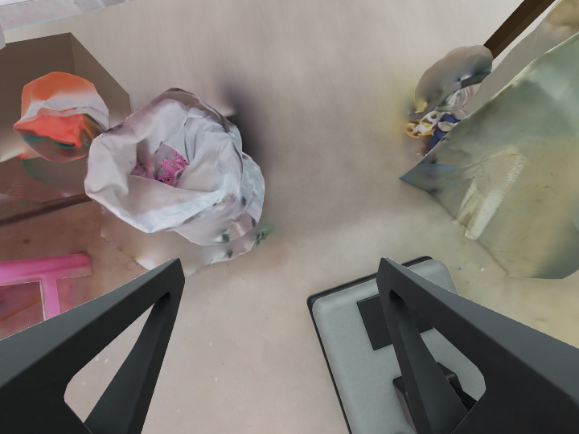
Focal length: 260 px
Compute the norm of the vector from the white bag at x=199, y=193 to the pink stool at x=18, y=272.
About 576 mm, straight-line.
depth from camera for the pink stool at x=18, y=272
It's about 741 mm away.
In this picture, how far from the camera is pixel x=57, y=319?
The camera is 64 mm from pixel x=57, y=319.
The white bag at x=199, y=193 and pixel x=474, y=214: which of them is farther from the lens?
Probably pixel x=474, y=214.
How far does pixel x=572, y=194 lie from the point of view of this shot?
It's about 638 mm away.
